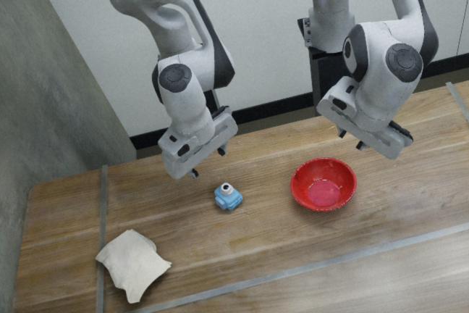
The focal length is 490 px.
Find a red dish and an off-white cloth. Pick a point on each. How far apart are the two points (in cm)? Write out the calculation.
Red dish: at (329, 174), depth: about 127.8 cm
Off-white cloth: at (132, 251), depth: about 120.9 cm
Difference across the image: about 53.4 cm
Depth difference = 127.8 - 120.9 = 6.9 cm
Straight-line distance = sqrt(difference across the image^2 + depth difference^2) = sqrt(53.4^2 + 6.9^2) = 53.8 cm
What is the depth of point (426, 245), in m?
1.13
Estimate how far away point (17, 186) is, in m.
1.36
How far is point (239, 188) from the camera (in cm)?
131.0
